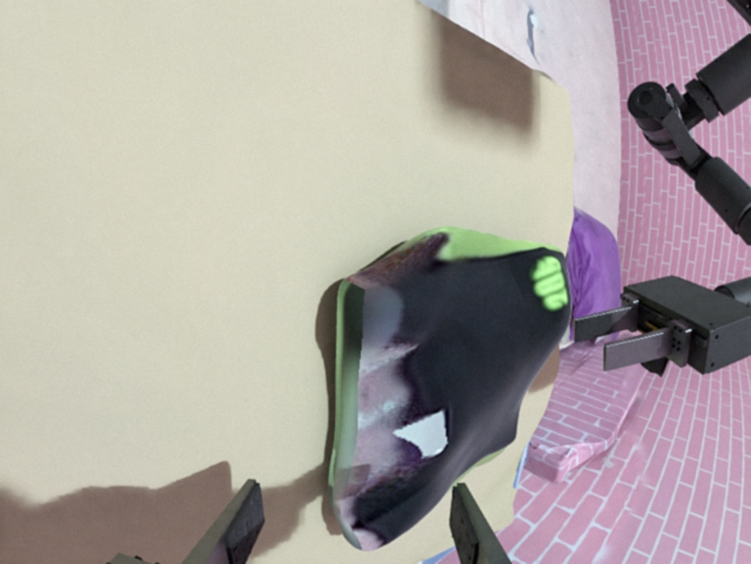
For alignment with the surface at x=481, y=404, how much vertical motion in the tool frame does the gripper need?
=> Up: 1.7 centimeters
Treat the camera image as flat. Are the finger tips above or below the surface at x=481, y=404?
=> Below
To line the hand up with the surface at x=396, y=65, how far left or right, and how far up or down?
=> Right: 2.3 centimeters, up: 24.1 centimeters
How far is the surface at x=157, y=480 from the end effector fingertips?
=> ~11.2 centimeters
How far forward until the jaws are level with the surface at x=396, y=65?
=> ~6.0 centimeters
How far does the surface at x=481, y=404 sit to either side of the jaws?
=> Right: 8.4 centimeters
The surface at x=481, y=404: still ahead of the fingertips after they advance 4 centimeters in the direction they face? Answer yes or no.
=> Yes
